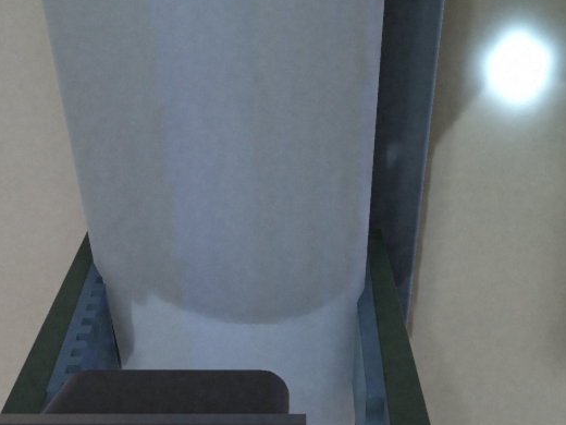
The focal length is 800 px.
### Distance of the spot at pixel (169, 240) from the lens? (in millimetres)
132

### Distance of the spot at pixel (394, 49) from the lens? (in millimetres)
144

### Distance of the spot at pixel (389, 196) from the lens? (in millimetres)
163

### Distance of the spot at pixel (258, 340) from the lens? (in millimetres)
142

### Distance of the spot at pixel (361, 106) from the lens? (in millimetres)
122

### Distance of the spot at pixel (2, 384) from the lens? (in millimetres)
296

